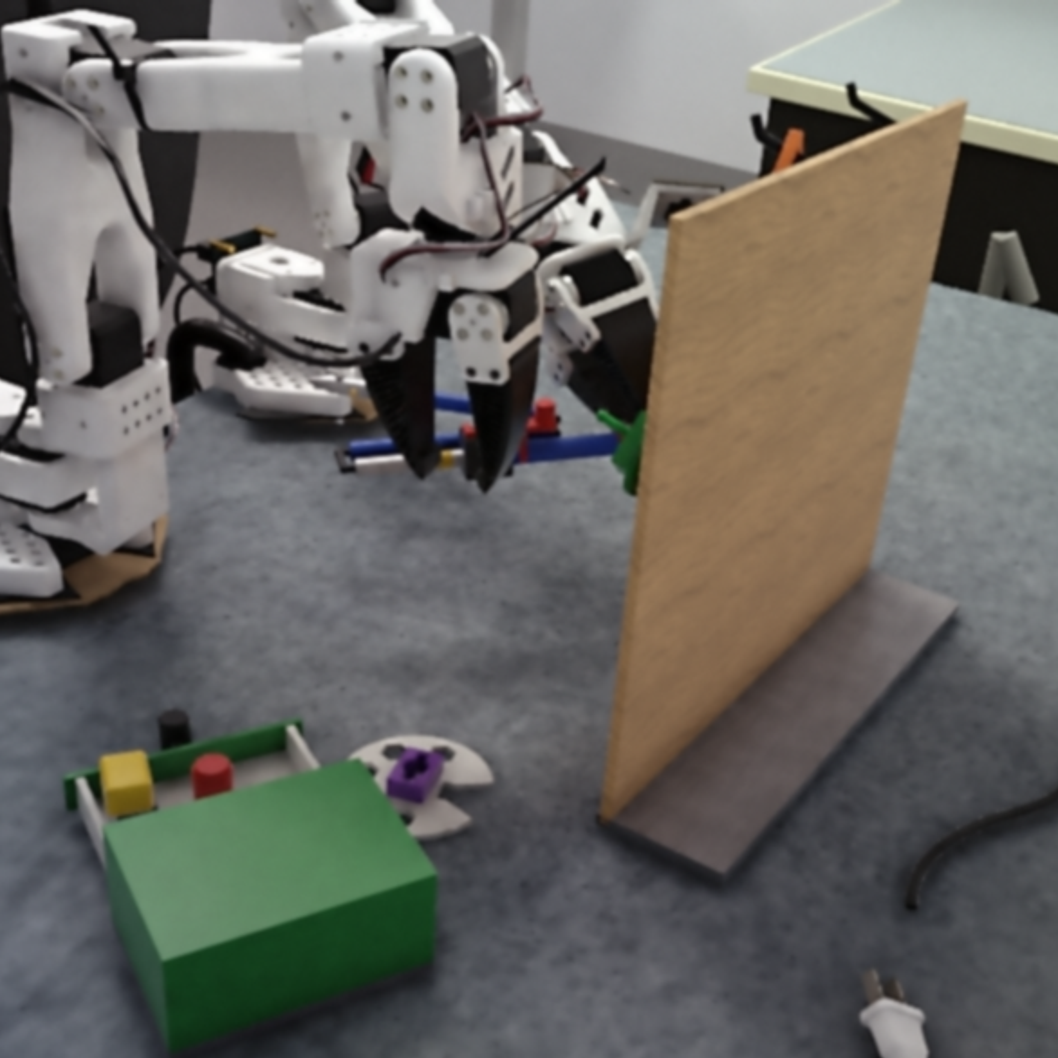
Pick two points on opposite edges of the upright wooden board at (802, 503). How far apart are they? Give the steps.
True size ≈ 33.2 cm
Edge pixels: (761, 839), (854, 83)
Apparent size = √((854 - 761)² + (839 - 83)²) = 762 px
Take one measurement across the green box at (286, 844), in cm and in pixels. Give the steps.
True size ≈ 10.1 cm
Edge pixels: (110, 915), (391, 803)
Apparent size = √((391 - 110)² + (915 - 803)²) = 302 px
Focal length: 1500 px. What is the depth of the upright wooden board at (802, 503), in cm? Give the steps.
Distance from the camera = focal length × true size / apparent size = 1500 × 33.2 / 762 = 65.4 cm
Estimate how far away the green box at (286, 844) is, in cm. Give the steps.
Distance from the camera = focal length × true size / apparent size = 1500 × 10.1 / 302 = 50.2 cm
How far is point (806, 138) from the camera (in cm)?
185.7
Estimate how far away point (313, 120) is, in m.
0.55
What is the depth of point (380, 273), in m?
0.57
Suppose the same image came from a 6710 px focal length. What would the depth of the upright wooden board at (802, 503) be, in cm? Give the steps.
Distance from the camera = focal length × true size / apparent size = 6710 × 33.2 / 762 = 292.4 cm
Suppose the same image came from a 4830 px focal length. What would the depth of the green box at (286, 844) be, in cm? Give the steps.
Distance from the camera = focal length × true size / apparent size = 4830 × 10.1 / 302 = 161.5 cm
